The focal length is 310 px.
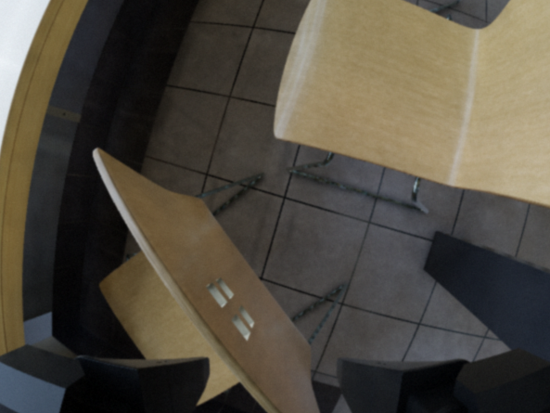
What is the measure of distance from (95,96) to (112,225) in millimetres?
548

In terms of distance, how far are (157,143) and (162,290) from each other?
68.6cm

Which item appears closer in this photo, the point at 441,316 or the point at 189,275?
the point at 189,275

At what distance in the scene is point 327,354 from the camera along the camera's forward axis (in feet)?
3.405

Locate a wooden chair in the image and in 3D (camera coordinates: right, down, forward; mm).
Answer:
(178,273), at (-76, 53, 232)

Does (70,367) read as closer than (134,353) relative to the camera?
Yes

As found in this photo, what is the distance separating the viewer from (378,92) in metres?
0.549

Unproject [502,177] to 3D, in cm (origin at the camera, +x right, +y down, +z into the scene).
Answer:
(34.9, -4.0, 38.1)

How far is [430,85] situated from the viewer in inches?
21.21

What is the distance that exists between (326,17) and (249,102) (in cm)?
54.6

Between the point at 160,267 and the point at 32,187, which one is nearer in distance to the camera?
the point at 160,267

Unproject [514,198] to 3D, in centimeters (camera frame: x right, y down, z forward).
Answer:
(33.5, -0.7, 33.9)

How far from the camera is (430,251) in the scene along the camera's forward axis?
3.084 ft

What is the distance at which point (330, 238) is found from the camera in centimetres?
102.2

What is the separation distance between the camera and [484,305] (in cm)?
50.4

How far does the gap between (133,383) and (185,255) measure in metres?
0.200

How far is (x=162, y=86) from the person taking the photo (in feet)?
3.702

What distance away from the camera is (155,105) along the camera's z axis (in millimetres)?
1137
